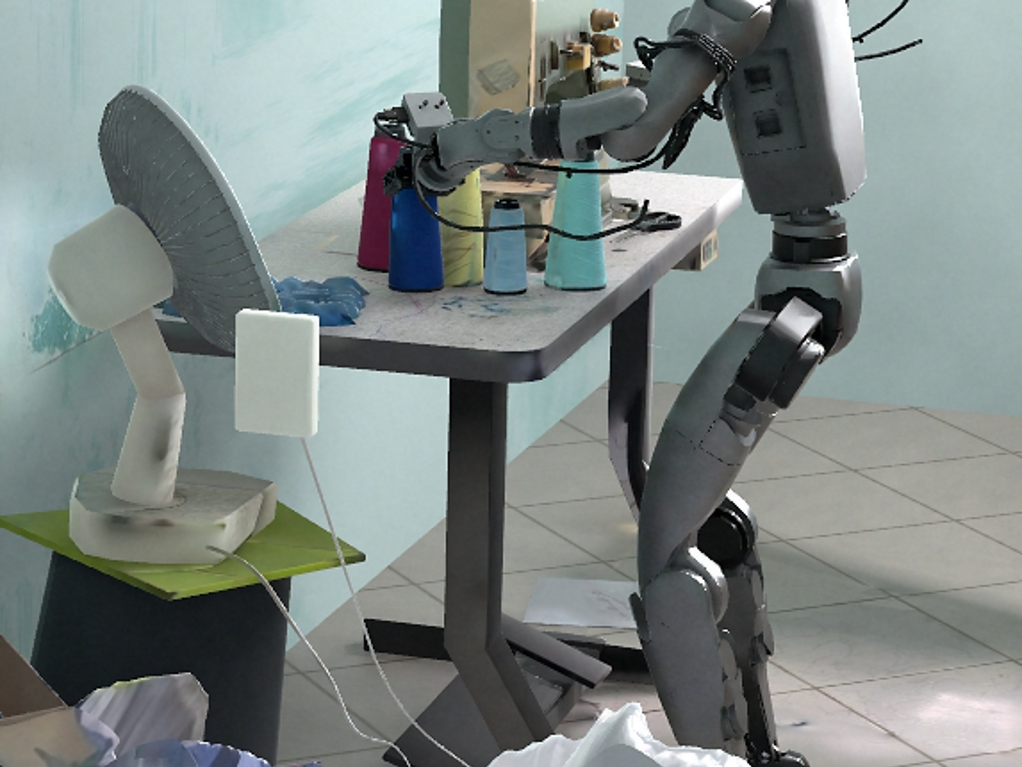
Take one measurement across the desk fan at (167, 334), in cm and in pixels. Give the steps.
Real size: about 50.6 cm
Opposite edges: (146, 87), (188, 563)
Size in the image = sqrt((188 - 146)^2 + (563 - 87)^2) = 478 px
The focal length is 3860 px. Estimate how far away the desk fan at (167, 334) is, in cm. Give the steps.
Distance from the camera = focal length * real size / size in the image = 3860 * 50.6 / 478 = 408.6 cm
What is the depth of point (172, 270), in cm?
406.4
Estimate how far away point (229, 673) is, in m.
4.128
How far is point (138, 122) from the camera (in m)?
3.999
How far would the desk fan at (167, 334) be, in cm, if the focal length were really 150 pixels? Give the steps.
Distance from the camera = focal length * real size / size in the image = 150 * 50.6 / 478 = 15.9 cm
